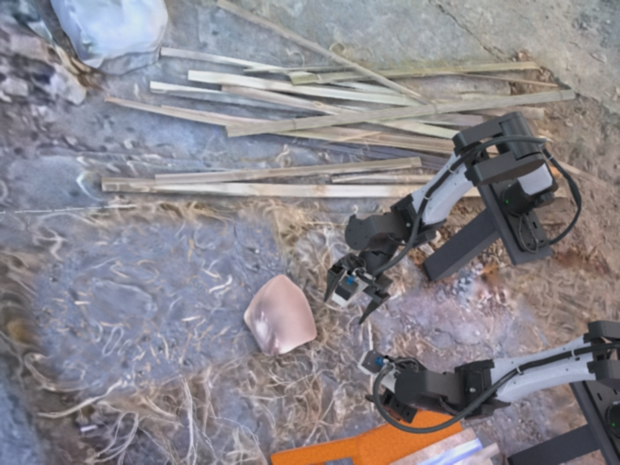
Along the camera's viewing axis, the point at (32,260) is 1.88 m out.
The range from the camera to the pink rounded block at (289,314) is 1.98 m.
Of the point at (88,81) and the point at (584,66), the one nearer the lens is the point at (88,81).
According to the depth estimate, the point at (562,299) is 2.29 m from the camera.
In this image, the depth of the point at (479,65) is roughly 2.48 m.
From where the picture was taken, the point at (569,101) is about 2.59 m away.
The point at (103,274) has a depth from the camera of 1.93 m.
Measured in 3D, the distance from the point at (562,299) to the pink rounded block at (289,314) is 0.71 m.
